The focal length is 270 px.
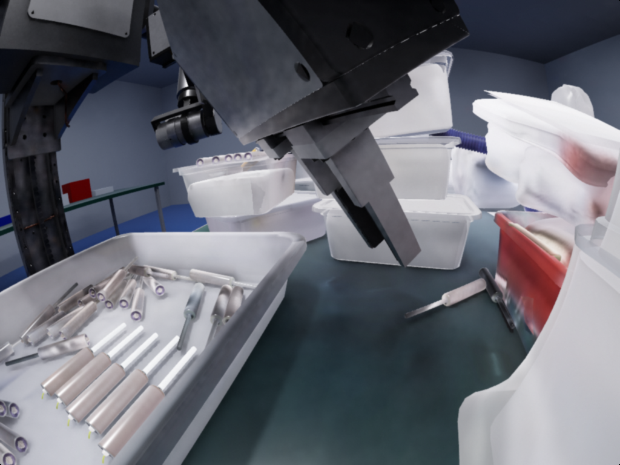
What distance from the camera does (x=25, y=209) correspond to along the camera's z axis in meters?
0.350

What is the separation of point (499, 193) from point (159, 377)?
58.6cm

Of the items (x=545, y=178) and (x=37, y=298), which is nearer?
(x=545, y=178)

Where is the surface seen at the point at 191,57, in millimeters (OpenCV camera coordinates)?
(-56, -84, 99)

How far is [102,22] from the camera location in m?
0.256

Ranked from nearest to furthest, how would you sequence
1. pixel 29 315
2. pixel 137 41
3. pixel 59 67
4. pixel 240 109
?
pixel 240 109 → pixel 29 315 → pixel 59 67 → pixel 137 41

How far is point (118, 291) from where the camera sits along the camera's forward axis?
0.690 feet

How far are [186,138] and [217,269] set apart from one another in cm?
34.4

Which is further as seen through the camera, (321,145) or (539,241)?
(539,241)

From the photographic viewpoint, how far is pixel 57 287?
18.1 cm

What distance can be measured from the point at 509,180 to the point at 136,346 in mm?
312

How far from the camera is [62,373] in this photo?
9.9 centimetres

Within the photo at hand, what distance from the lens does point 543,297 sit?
0.107 metres

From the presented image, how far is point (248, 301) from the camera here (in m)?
0.126

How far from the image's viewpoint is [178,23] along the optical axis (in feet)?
0.242

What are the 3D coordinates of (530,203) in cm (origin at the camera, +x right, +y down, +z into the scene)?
(15.6, -2.1, 14.3)

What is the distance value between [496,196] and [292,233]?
1.471 ft
